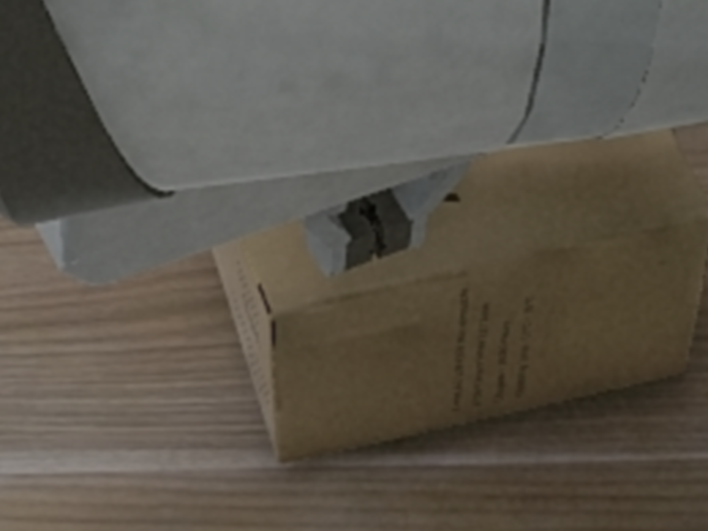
If I'm looking through this camera, how far away is the spot at pixel (537, 491) in centimetres?
=> 62.6 cm.
Please report the distance between the lens and the spot at pixel (545, 4). (in centimetres)
=> 28.6 cm.
Tell me how far into the scene the spot at pixel (175, 513) sits, measured from the camera. (in centimetres)
=> 62.4 cm.
Along the viewing direction, how far away is the spot at pixel (300, 12) in centimetres?
=> 27.6 cm.
What is the true 3D distance from the spot at pixel (428, 121) to the spot at pixel (545, 4) in centimetres?
=> 2.8 cm.
What's the distance from my viewpoint to the spot at pixel (693, 262) in centimetres?
=> 61.1 cm.
